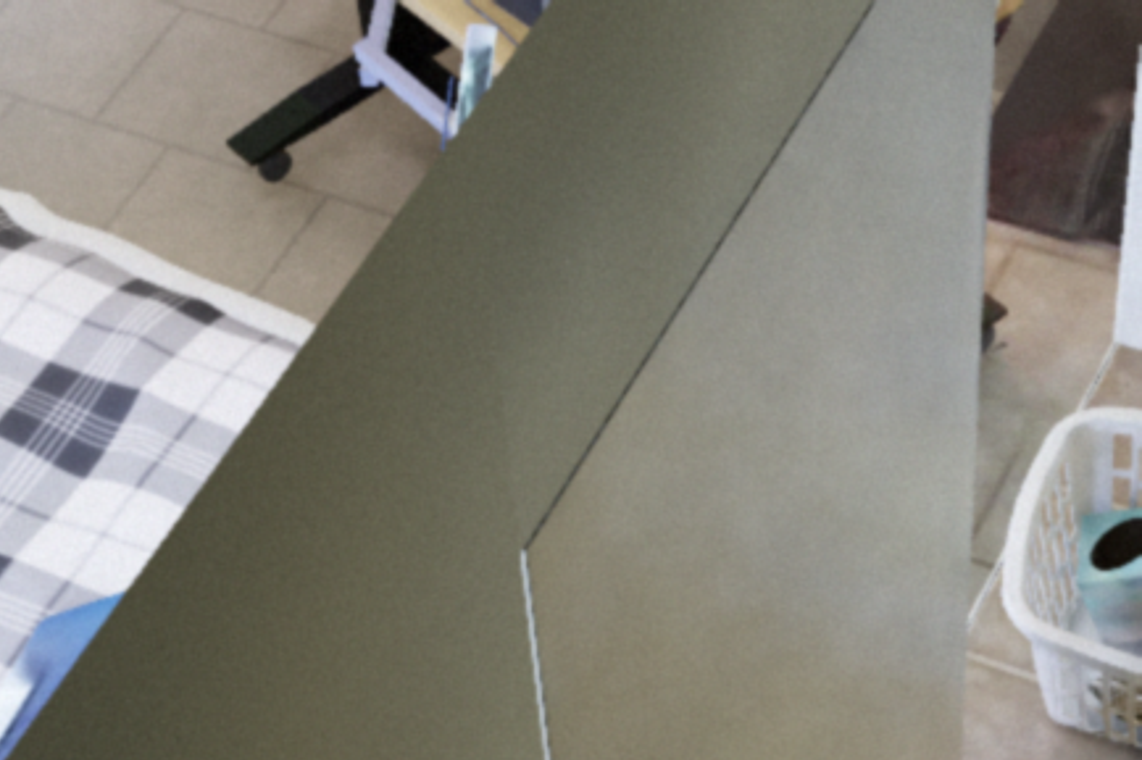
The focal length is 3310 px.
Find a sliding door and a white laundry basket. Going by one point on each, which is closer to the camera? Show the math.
Sliding door: at (814, 577), depth ≈ 308.3 cm
White laundry basket: at (1080, 642), depth ≈ 394.2 cm
Comparison: 308.3 < 394.2
Closer: sliding door
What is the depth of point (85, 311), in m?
4.463
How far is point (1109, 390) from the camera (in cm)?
452.7
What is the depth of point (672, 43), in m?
2.302
